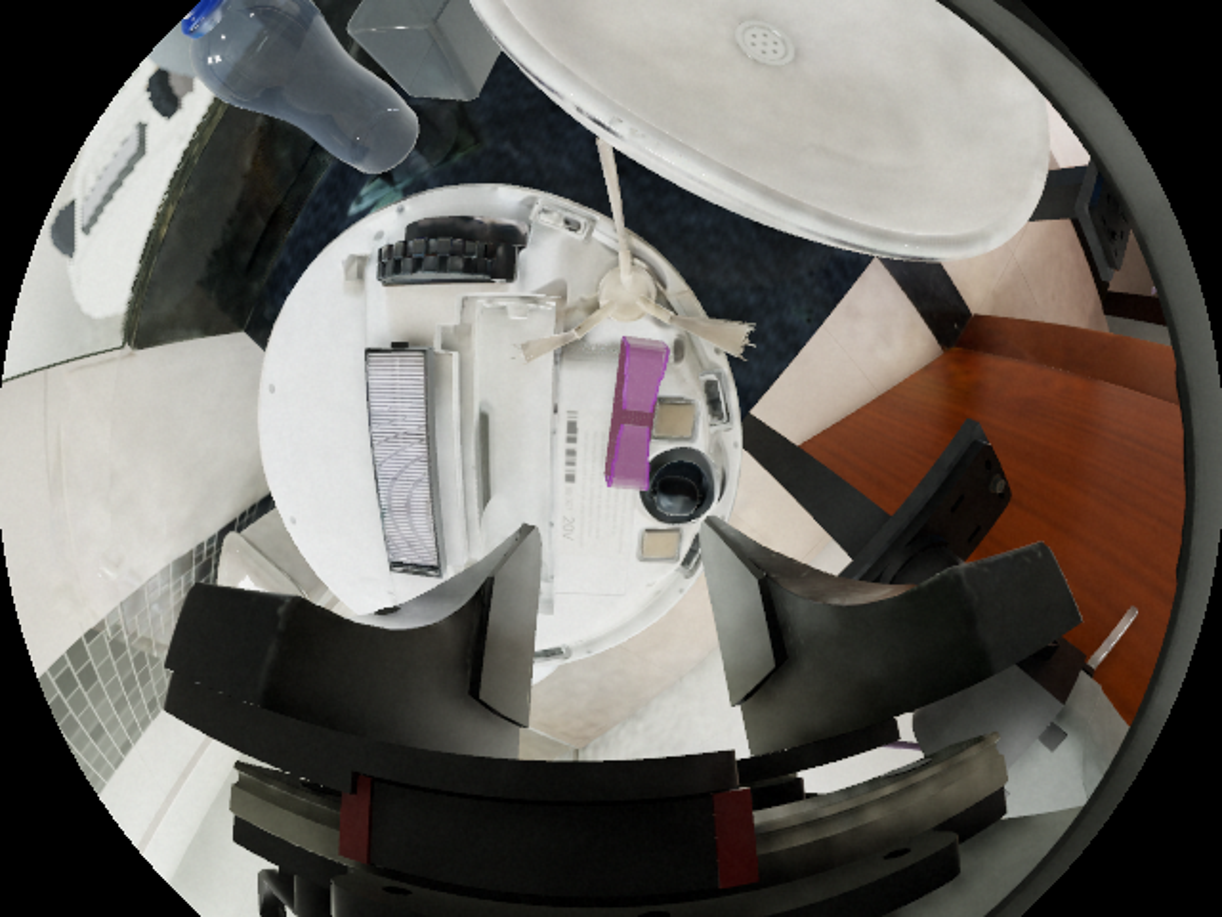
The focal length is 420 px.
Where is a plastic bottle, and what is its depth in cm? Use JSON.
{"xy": [319, 96], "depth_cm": 12.7}
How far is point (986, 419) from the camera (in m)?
0.740
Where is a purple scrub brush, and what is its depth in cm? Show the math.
Position in the image: (627, 415)
Endpoints: (626, 489), (646, 338)
Apparent size = √((646 − 626)² + (489 − 338)²) = 152 px
True size ≈ 7.6 cm
Depth = focal length × true size / apparent size = 420 × 7.6 / 152 = 21.0 cm
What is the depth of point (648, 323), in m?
0.236
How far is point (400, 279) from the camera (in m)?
0.209
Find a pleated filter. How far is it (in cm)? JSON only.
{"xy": [421, 535], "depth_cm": 24.9}
